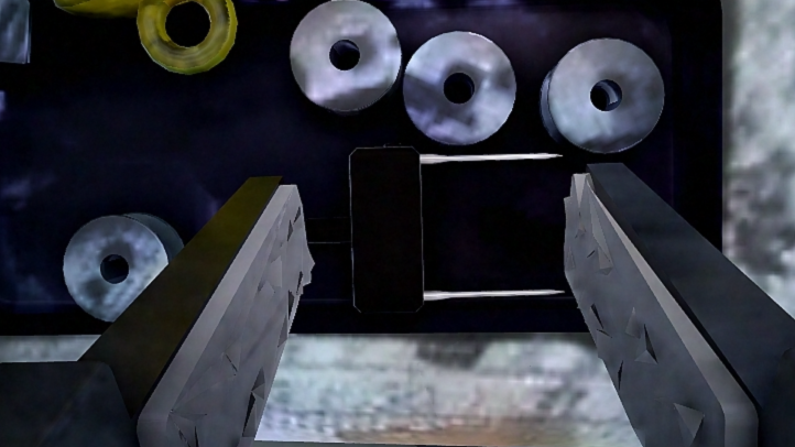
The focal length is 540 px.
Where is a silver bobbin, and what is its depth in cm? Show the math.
Location: (319, 25)
Opposite edges: (305, 15), (389, 100)
Size in the image = √((389 - 305)² + (100 - 15)²) = 120 px
Real size ≈ 2.3 cm
Depth = focal length · real size / size in the image = 540 · 2.3 / 120 = 10.3 cm
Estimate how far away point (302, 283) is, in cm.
6.6
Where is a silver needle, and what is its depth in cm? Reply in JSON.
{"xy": [428, 295], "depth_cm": 11.0}
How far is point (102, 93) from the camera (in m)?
0.117
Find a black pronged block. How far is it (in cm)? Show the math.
Location: (379, 252)
Opposite edges: (361, 147), (366, 312)
Size in the image = √((366 - 361)² + (312 - 147)²) = 165 px
Real size ≈ 3.3 cm
Depth = focal length · real size / size in the image = 540 · 3.3 / 165 = 10.8 cm
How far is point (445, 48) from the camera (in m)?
0.103
